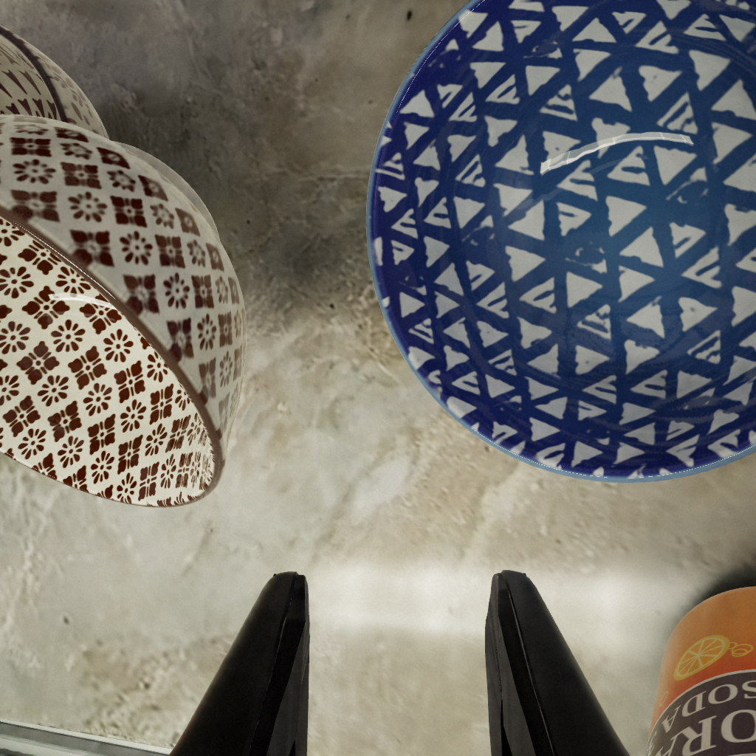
the surface at [476, 43] sideways correction (m): right: 0.019
lateral correction for the surface at [88, 681]: left
left/right shift for the surface at [636, 660] (m): right: 0.082
gripper advance to level with the surface at [636, 660] (m): 0.083
forward gripper travel left to the surface at [88, 681] (m): 0.138
